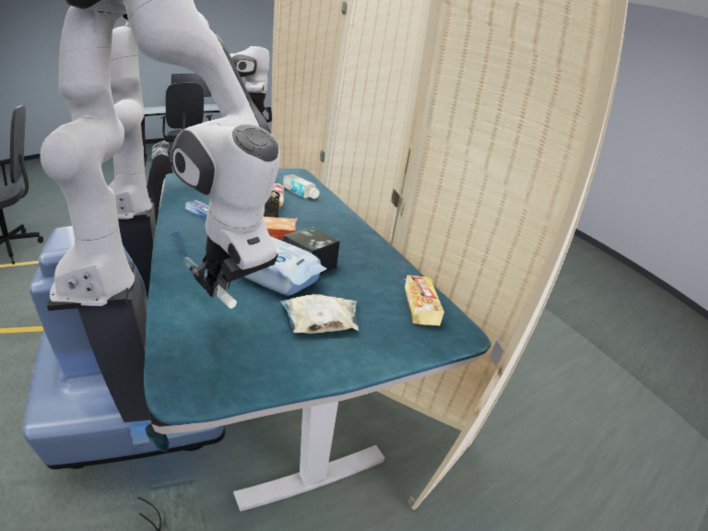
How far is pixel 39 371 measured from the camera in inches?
35.93

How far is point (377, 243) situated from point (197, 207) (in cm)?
61.3

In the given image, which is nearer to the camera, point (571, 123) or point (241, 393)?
point (241, 393)

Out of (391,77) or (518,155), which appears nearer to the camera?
(518,155)

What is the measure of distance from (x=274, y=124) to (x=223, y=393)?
181.7 centimetres

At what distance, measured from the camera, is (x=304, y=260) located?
814mm

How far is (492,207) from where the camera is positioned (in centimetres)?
98.8

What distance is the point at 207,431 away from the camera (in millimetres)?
1043

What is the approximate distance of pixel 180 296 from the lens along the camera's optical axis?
747 millimetres

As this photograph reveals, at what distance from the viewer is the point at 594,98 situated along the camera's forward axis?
726 millimetres

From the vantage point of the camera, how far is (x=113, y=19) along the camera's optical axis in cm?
46.3

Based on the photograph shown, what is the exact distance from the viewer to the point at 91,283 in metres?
0.653

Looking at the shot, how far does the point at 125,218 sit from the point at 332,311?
82.5 cm

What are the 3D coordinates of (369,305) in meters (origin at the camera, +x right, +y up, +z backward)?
(0.035, -0.091, -0.822)

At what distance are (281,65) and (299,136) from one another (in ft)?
1.450

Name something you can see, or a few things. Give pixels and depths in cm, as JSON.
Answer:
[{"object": "yellow snack box", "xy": [424, 299], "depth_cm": 80.3}, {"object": "clear bottle", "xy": [298, 182], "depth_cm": 140.5}]

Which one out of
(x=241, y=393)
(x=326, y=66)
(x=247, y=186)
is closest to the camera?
(x=247, y=186)

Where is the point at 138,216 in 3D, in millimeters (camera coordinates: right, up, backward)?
(-723, 166, -1067)
